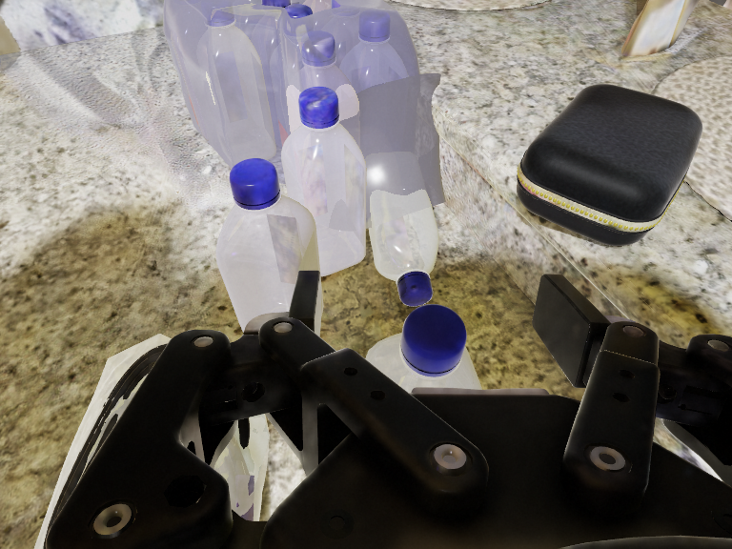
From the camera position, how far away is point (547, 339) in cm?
15.3

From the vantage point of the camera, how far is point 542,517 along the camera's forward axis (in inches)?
2.75

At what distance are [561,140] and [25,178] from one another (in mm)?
599

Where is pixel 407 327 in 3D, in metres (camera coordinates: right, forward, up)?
(0.019, 0.213, -0.025)

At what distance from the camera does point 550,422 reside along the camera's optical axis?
0.293 ft

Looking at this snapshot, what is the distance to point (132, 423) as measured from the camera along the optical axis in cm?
8.2

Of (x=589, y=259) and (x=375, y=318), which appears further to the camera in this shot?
(x=375, y=318)

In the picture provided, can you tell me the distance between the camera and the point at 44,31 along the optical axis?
0.754 m

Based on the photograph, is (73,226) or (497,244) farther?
(73,226)

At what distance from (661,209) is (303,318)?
0.924 ft

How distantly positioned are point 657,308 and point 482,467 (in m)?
0.299

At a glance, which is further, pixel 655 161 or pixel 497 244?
pixel 497 244

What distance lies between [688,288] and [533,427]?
29.4 cm

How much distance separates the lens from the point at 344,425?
10.1cm

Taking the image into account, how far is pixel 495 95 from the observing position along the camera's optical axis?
1.535ft

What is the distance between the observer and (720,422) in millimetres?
120

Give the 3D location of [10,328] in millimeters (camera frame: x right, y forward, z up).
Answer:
(-328, 421, -50)

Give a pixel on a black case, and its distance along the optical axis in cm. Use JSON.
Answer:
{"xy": [622, 140], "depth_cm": 31.8}
